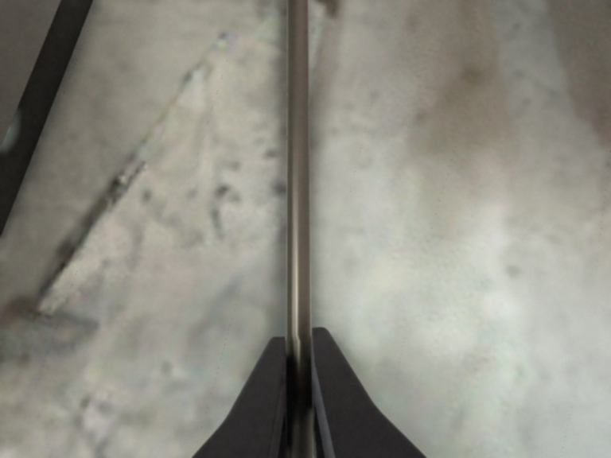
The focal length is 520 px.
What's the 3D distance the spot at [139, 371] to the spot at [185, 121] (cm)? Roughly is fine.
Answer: About 6cm.
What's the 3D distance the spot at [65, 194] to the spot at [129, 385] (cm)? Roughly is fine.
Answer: About 5cm.
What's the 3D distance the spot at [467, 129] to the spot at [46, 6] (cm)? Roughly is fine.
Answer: About 11cm.
